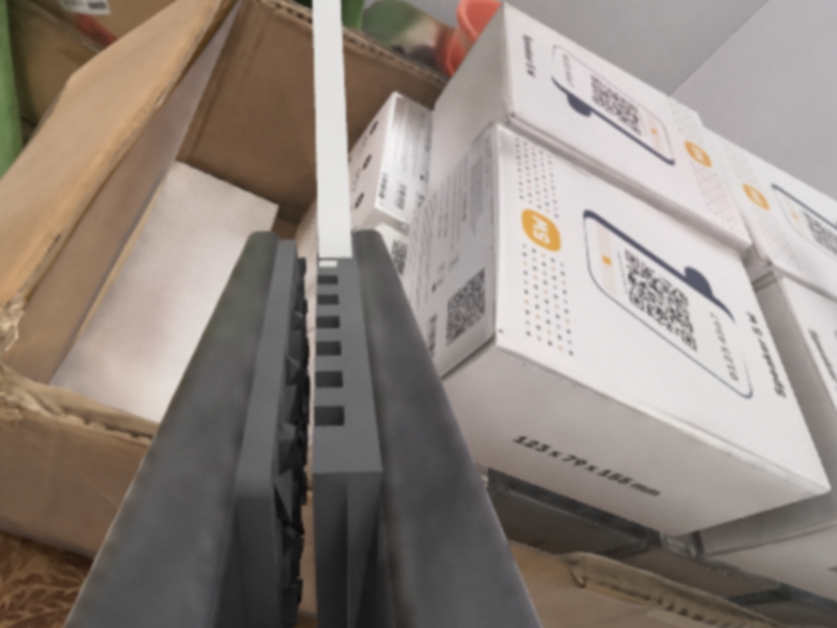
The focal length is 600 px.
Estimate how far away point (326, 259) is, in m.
0.061
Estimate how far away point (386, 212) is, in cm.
33.8
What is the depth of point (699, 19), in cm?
125.7
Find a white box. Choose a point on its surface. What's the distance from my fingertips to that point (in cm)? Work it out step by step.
Where the fingertips would meet: pixel (317, 321), depth ~ 7.3 cm
White box: pixel (656, 407), depth ~ 20.9 cm
Forward = object depth - fingertip depth = 20.9 - 7.3 = 13.6 cm
Right of the fingertips ~ 11.1 cm
Down from the fingertips ~ 4.2 cm
Total distance = sqrt(forward**2 + right**2 + down**2) = sqrt(13.6**2 + 11.1**2 + 4.2**2) = 18.1 cm
